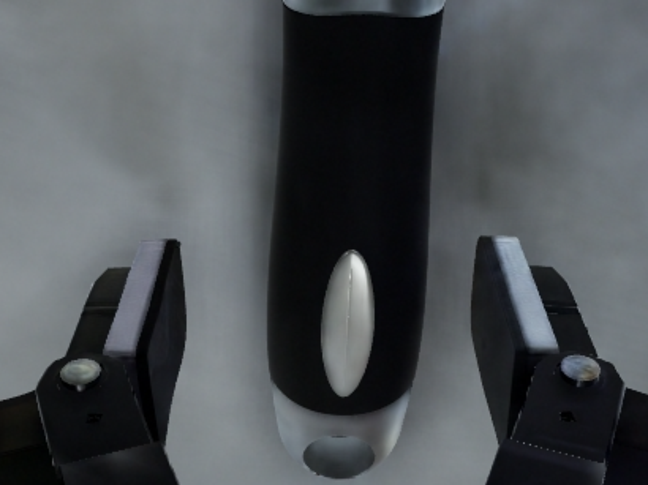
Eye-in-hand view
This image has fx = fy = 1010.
nearer to end effector the surface at 465,294 vs the surface at 154,11 ... The surface at 465,294
